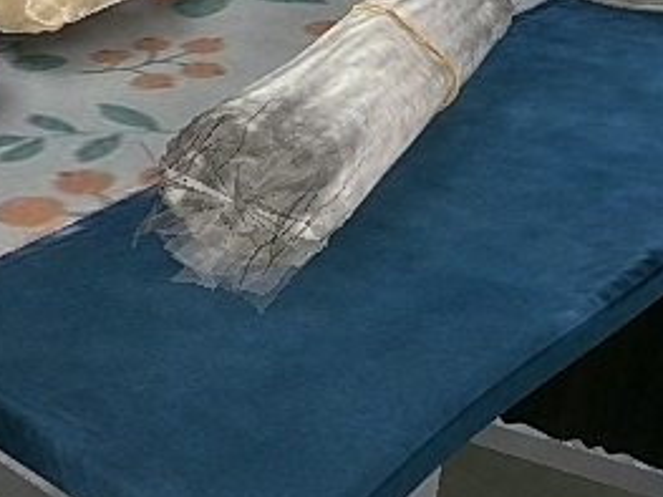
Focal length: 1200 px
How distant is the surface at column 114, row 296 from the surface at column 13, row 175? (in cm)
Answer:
around 8.7 centimeters
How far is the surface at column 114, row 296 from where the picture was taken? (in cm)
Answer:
around 33.5 centimeters
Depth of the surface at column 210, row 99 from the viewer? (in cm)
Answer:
around 46.8 centimeters
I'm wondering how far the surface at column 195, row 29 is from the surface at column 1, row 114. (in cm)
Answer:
around 12.6 centimeters
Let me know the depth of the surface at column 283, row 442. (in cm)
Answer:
around 28.1 centimeters
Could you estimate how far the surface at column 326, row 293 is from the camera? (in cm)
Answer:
around 34.3 centimeters
